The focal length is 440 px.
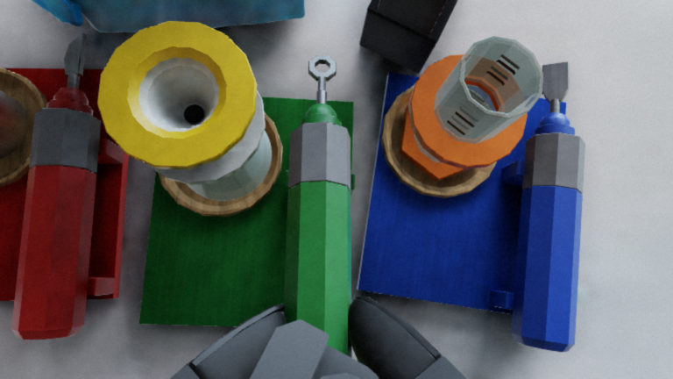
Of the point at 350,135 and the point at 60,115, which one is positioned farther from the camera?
the point at 350,135

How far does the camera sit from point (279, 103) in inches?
7.25

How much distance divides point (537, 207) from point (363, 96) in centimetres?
8.4

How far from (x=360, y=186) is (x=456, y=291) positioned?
57 millimetres

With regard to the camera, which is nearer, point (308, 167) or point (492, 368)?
point (308, 167)

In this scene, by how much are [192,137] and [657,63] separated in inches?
8.29

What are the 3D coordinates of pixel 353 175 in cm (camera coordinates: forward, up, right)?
(16.6, 0.5, 0.6)

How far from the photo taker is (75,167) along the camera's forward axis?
0.498 ft

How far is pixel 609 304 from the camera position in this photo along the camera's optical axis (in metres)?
0.183

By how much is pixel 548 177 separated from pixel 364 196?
0.229 ft

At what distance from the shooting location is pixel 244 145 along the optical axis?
13.5cm

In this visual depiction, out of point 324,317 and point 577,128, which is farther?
point 577,128

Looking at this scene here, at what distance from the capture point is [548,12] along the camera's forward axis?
0.206 metres

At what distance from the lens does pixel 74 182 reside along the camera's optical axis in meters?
0.151

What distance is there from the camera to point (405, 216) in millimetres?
179

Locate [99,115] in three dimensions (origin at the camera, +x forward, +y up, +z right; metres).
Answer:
(0.179, 0.030, -0.095)

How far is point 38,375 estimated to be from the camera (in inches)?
6.54

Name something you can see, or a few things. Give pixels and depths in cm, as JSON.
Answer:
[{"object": "yellow-rimmed vessel", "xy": [166, 77], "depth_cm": 12.2}, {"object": "cylinder", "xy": [464, 137], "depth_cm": 14.5}, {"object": "green handle", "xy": [329, 151], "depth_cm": 13.8}]
